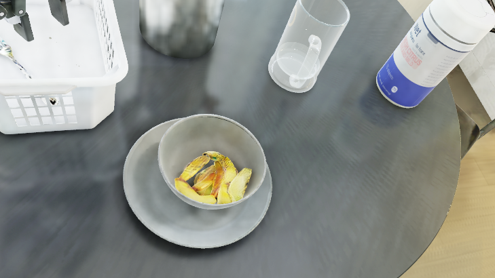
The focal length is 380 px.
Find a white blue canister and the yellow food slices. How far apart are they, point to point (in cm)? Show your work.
White blue canister: pixel (406, 67), depth ≈ 70.0 cm
Yellow food slices: pixel (210, 184), depth ≈ 50.4 cm
Difference across the image ≈ 38.8 cm
Depth difference = 70.0 − 50.4 = 19.6 cm
Straight-line distance = √(difference across the image² + depth difference²) = √(38.8² + 19.6²) = 43.5 cm
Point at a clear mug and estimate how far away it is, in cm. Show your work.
Position in the image: (305, 37)
Edge pixels: (284, 29), (330, 52)
Apparent size = √((330 − 284)² + (52 − 29)²) = 51 px
Physical size ≈ 8.4 cm
Distance from the camera = focal length × physical size ÷ apparent size = 380 × 8.4 ÷ 51 = 62.6 cm
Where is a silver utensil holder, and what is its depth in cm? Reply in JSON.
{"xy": [190, 17], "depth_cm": 57.0}
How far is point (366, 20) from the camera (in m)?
0.88
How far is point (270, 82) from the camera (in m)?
0.68
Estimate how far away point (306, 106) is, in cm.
68.4
